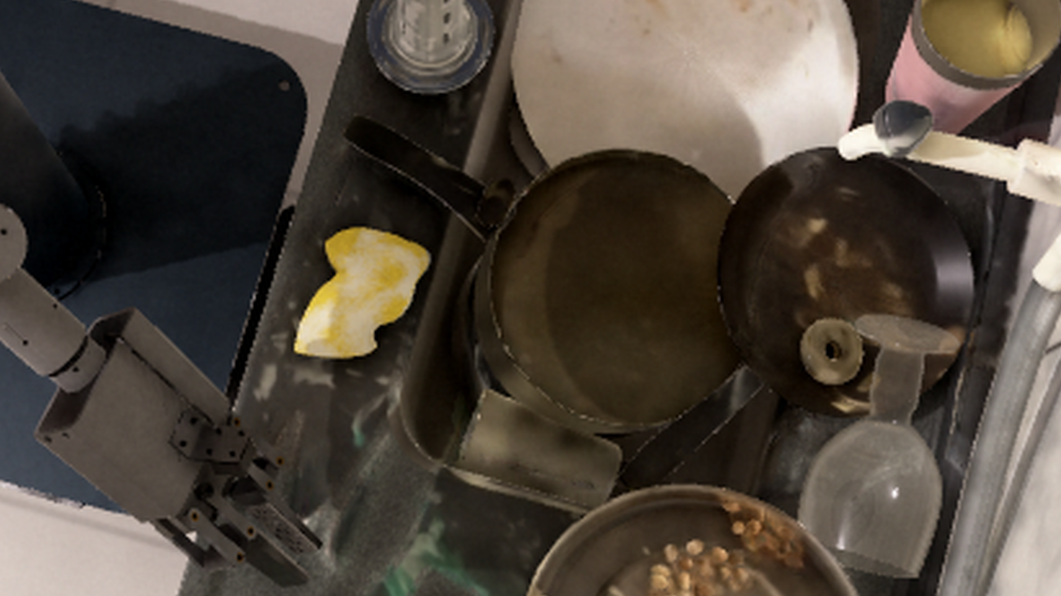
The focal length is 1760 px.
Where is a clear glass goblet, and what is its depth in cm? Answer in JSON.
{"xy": [873, 465], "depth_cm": 114.5}
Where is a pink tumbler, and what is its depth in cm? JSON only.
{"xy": [966, 68], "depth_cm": 116.6}
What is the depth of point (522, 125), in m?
1.42
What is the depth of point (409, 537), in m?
1.22
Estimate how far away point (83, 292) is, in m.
1.88
